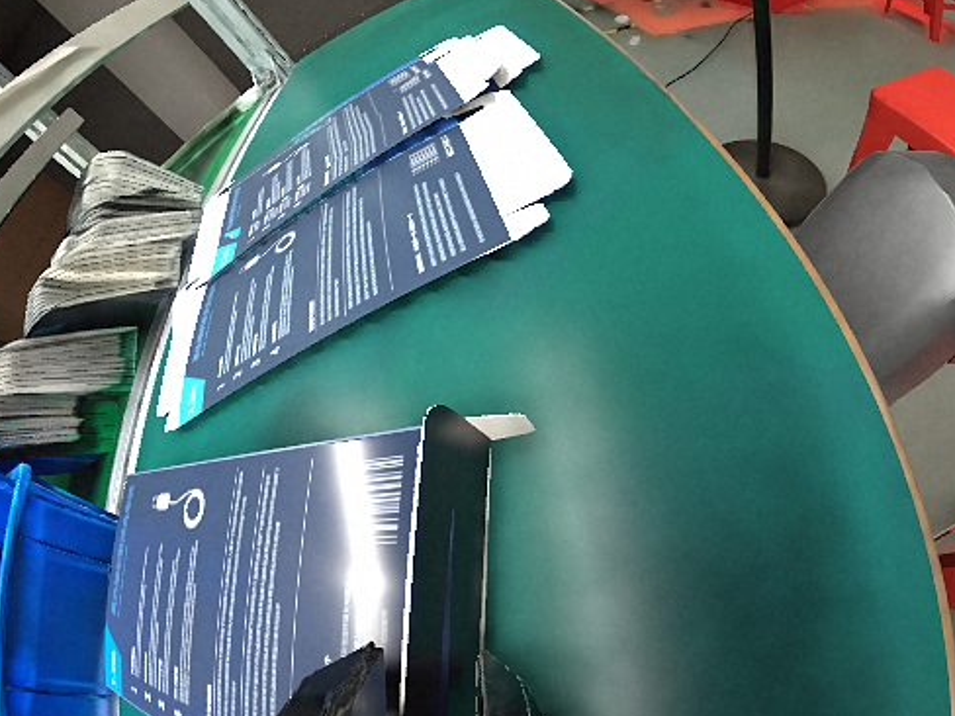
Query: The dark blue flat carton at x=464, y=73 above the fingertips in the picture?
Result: Yes
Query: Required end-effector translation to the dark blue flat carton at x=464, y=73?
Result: Right by 5 mm; up by 207 mm; forward by 151 mm
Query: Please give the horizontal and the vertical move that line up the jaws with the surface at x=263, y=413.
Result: Left by 70 mm; up by 37 mm
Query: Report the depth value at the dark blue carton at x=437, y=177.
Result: 165 mm
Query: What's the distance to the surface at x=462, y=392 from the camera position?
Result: 127 mm
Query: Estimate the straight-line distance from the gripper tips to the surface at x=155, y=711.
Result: 111 mm
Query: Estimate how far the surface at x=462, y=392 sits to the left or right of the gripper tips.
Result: Right by 7 mm
